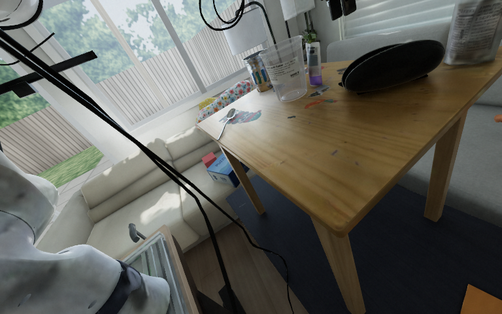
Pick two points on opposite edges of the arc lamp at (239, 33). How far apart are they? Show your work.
Actual size ~ 35.7 cm
Opposite edges: (226, 39), (263, 24)
Size in pixels = sqrt((263 - 226)**2 + (39 - 24)**2) = 40 px
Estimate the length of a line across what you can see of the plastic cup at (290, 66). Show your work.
Actual size ~ 16.7 cm
Opposite edges: (279, 42), (303, 96)
Size in pixels = sqrt((303 - 279)**2 + (96 - 42)**2) = 59 px
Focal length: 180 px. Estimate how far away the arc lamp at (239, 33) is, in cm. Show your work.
Depth = focal length * actual size / size in pixels = 180 * 35.7 / 40 = 160.7 cm
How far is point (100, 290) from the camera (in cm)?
32.0
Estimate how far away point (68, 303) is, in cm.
28.5
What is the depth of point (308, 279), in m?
0.633
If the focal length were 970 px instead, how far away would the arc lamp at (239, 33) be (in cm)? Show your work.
Depth = focal length * actual size / size in pixels = 970 * 35.7 / 40 = 865.7 cm
